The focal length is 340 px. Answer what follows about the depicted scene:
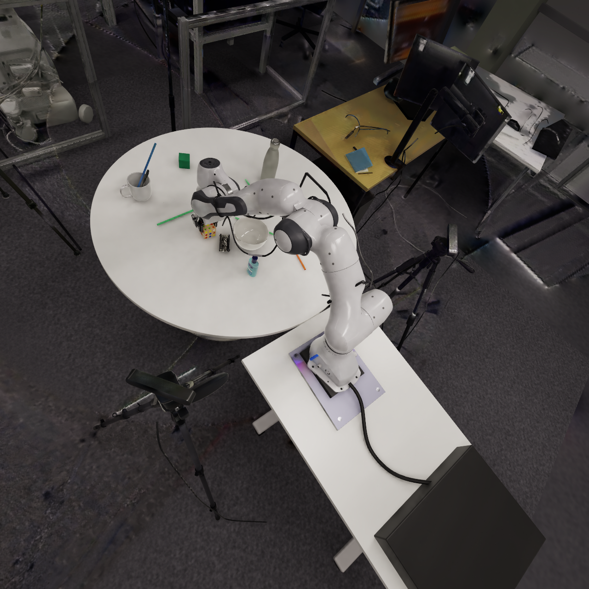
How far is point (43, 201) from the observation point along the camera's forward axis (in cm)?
218.7

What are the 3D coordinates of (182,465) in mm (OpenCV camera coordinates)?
(-558, 854, 1707)

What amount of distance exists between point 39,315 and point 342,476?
1.78 m

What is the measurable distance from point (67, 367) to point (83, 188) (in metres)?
1.24

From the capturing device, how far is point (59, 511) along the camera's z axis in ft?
4.97

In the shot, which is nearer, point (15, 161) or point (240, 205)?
point (240, 205)

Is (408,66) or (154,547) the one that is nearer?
(154,547)

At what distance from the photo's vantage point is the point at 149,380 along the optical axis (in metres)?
0.86

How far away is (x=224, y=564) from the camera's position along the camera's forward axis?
5.138ft

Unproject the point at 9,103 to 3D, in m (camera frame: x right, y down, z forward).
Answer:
(-1.863, -1.250, 2.241)

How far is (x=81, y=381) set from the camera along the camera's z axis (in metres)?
1.78

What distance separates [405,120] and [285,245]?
6.224 ft

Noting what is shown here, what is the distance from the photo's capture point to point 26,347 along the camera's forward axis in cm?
179.1

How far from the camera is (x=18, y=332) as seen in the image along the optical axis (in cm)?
181.5

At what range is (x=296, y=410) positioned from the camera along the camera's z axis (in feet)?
4.08

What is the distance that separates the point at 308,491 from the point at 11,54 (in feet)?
10.41
